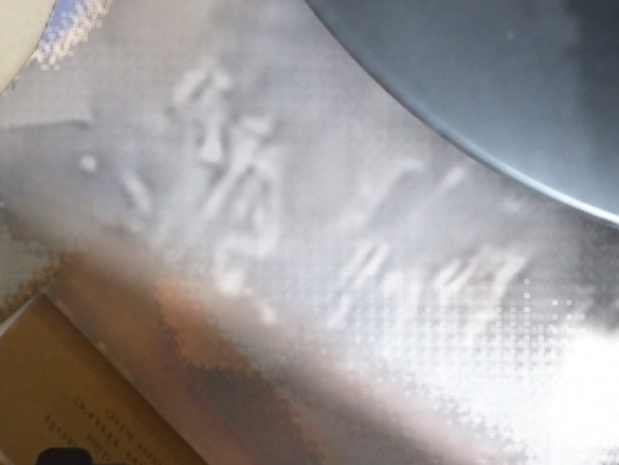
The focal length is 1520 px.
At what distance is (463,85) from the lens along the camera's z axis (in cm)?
29.5

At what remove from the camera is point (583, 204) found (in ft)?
0.979

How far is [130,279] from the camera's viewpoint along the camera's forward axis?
12.60 inches

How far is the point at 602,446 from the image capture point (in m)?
0.318

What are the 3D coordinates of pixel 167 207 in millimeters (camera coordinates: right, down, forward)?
(-28, -5, 315)

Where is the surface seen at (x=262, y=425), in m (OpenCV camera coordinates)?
(-0.010, 0.041, 0.326)

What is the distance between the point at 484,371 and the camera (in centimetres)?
31.6

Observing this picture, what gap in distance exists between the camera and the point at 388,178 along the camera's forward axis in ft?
1.007

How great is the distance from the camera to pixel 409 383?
1.047ft

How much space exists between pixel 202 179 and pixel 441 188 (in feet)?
0.157

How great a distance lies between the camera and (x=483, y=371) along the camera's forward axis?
31.6cm

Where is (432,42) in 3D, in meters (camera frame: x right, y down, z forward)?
(0.024, -0.036, 0.293)

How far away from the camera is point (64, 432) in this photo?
29.1cm
